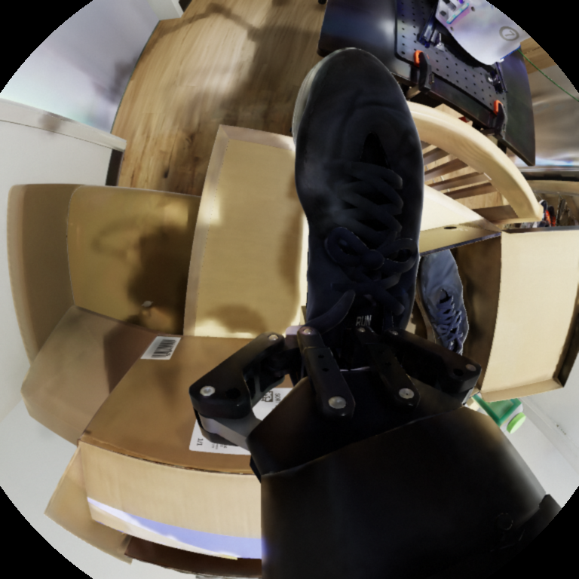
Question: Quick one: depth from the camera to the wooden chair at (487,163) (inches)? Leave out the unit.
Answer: 10.5

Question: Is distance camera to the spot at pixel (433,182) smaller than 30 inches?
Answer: No.

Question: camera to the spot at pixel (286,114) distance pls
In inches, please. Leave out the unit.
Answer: 36.9

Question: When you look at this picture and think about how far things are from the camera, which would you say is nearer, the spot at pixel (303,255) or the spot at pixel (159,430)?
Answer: spot at pixel (159,430)

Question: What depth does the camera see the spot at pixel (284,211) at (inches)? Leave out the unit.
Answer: 14.0

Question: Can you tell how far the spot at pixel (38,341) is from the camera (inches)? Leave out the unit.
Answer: 19.4

